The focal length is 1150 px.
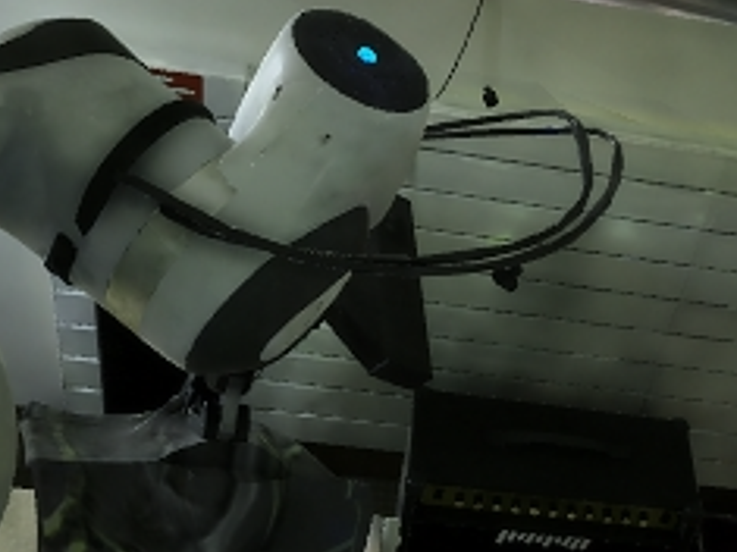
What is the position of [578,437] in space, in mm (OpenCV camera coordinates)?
(348, 267, 1869)

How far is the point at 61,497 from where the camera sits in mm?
736

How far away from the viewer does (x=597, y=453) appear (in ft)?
6.141

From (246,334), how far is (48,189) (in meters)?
0.099

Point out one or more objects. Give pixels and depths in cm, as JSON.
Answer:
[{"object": "amplifier", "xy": [484, 484], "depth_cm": 180.0}]

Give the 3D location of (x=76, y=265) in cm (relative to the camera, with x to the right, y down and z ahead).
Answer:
(-12.2, -0.4, 51.5)

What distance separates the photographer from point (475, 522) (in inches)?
72.25

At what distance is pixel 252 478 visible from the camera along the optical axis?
73.0cm

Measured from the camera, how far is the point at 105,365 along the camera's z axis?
1.747 meters

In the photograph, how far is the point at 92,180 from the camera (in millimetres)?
495

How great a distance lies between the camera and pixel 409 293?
0.701 metres

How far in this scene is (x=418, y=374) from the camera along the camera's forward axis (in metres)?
0.674
